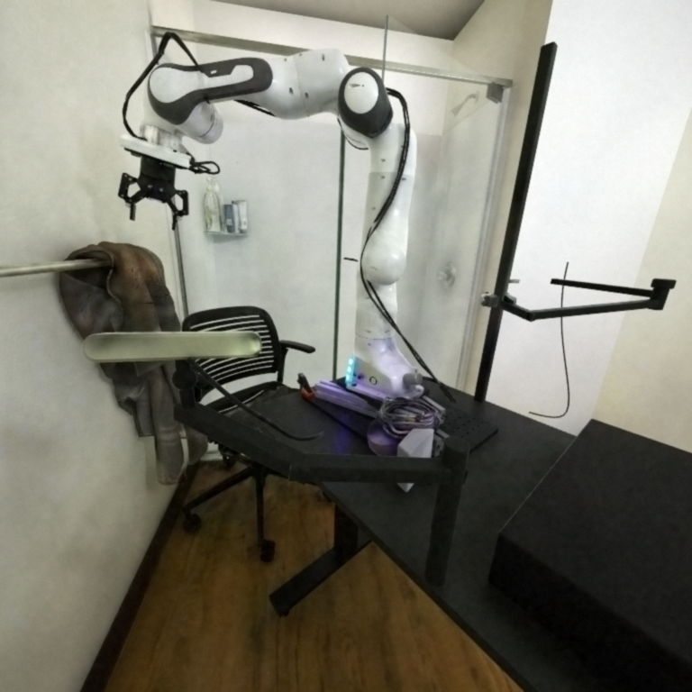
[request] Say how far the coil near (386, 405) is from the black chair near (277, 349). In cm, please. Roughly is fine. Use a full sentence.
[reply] The actual distance between the coil near (386, 405) and the black chair near (277, 349) is close to 91 centimeters.
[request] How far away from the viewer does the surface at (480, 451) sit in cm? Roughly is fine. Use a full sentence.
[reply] The image puts the surface at (480, 451) at a depth of 70 centimeters.
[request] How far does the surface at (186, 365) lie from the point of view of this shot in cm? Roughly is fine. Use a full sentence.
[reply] The surface at (186, 365) appears at a camera distance of 35 centimeters.
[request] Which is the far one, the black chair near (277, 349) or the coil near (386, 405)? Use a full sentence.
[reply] Of the black chair near (277, 349) and the coil near (386, 405), the more distant from the viewpoint is the black chair.
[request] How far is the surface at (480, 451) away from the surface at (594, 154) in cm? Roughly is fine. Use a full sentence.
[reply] distance from the surface at (480, 451) to the surface at (594, 154) is roughly 156 centimeters
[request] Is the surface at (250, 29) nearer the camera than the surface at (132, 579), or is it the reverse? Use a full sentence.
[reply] Measured from the camera, the closer of the surface at (250, 29) and the surface at (132, 579) is the surface at (132, 579).
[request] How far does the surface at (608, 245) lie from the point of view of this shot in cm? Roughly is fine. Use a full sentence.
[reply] The range from the camera to the surface at (608, 245) is 157 centimeters.
